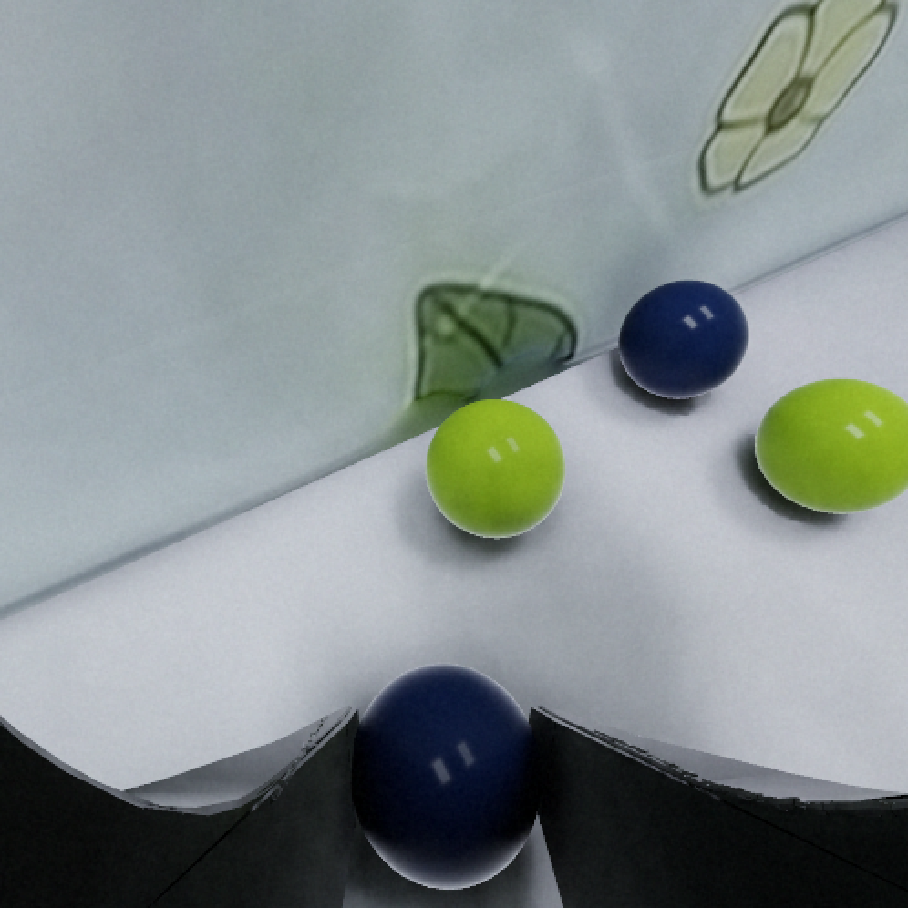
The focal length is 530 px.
**Would you say the green ball at column 854, row 456 is less than 150 mm from the gripper's fingertips? Format: JSON**
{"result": true}

